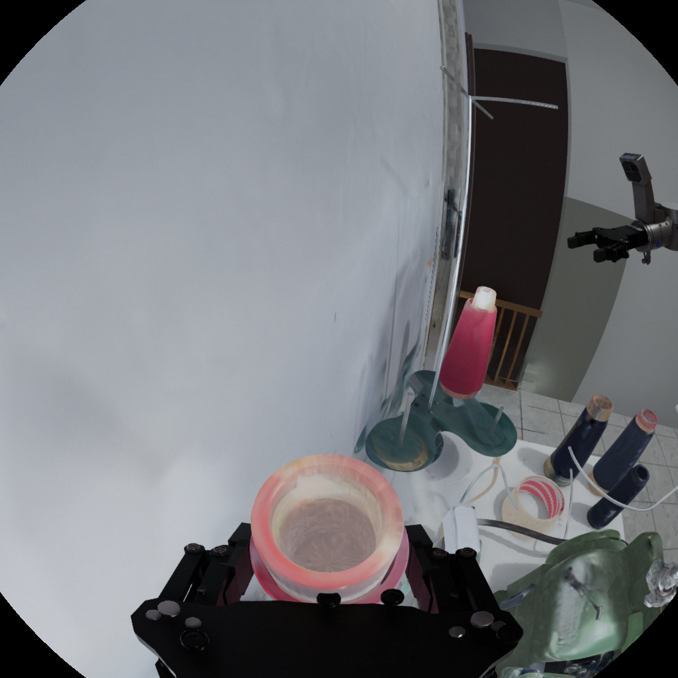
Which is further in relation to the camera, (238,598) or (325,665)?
(238,598)

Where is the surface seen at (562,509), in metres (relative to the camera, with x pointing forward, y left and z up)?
(0.283, -0.324, -0.247)

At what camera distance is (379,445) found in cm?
36.4

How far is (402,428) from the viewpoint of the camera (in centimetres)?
34.0

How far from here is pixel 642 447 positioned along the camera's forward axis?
0.26 metres

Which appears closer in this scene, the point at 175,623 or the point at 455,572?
the point at 175,623

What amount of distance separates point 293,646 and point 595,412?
463 millimetres

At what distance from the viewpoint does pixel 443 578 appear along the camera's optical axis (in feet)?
0.21

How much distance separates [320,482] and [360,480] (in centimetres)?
1.5

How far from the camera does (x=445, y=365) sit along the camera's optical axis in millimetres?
438

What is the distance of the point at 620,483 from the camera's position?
0.812ft

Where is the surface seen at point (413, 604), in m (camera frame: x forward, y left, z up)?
(0.240, -0.090, -0.319)

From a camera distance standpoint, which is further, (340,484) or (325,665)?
(340,484)

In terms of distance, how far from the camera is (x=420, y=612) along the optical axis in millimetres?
47

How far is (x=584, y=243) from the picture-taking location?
0.35 m

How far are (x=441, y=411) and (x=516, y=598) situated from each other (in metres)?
0.29

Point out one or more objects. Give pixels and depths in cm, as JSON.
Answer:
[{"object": "green thread stand", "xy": [432, 412], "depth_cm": 41.2}, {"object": "large red thread cone", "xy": [459, 375], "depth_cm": 41.6}, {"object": "black thread cone", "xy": [634, 482], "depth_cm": 21.8}, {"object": "masking tape roll", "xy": [527, 521], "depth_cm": 29.0}]

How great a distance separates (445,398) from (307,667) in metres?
0.45
